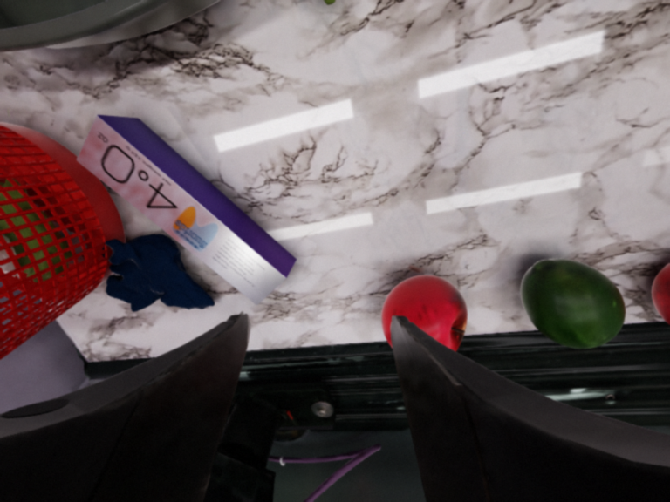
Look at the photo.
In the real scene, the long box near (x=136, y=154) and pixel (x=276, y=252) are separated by 13.4 cm, point to point.
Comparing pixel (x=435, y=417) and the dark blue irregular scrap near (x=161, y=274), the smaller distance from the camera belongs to pixel (x=435, y=417).
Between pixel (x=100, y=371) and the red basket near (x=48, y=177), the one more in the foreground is the red basket near (x=48, y=177).
